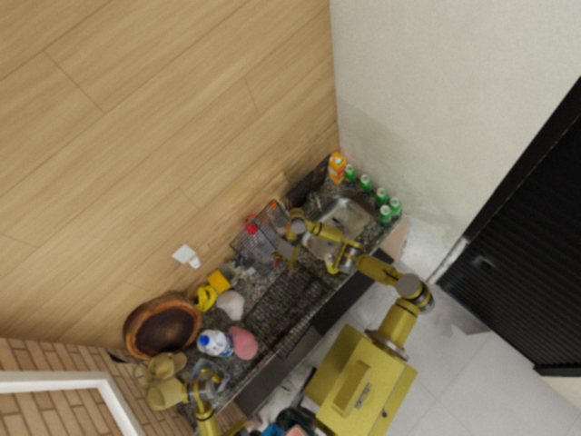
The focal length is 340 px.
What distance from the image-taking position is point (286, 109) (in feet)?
4.52

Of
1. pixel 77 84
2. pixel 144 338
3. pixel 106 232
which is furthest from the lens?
pixel 144 338

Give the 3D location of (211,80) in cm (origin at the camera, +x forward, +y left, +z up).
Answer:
(104.0, 23.7, 41.5)

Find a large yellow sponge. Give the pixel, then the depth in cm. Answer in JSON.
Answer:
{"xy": [217, 276], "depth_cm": 176.0}

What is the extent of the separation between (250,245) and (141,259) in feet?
1.60

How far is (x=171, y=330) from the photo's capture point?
1643 mm

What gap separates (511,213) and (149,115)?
4.366ft

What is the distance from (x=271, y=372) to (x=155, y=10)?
2229 mm

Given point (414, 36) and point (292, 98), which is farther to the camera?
point (292, 98)

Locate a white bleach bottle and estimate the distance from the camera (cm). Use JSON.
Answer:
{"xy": [215, 344], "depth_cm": 152.4}

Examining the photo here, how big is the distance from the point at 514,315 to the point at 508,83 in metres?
1.54

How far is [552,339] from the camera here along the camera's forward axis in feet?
5.89

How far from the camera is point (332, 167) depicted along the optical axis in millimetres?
1870

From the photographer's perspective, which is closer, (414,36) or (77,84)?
(77,84)

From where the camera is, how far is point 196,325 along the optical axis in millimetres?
1736

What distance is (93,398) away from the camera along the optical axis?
4.019 ft

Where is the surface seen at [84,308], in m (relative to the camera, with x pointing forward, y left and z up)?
(1.285, 0.767, -0.337)

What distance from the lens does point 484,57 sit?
89.3 centimetres

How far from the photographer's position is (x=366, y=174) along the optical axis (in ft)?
5.98
